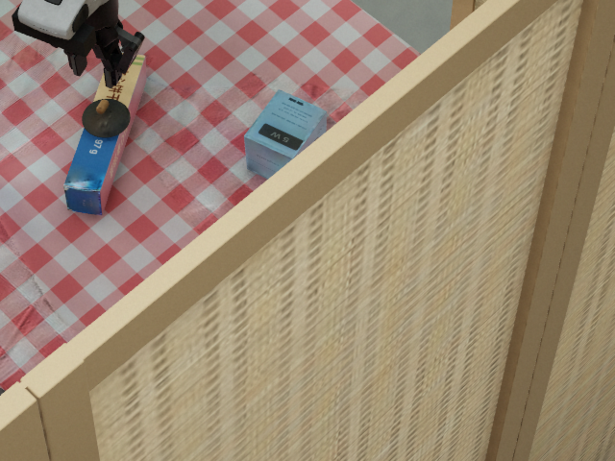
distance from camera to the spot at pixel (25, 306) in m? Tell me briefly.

It's roughly 2.08 m from the lens.

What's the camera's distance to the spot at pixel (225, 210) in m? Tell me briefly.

Roughly 2.15 m from the viewpoint.

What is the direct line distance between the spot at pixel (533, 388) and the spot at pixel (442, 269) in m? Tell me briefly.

It's about 0.39 m.

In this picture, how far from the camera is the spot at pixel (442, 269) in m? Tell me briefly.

Estimated at 1.23 m.

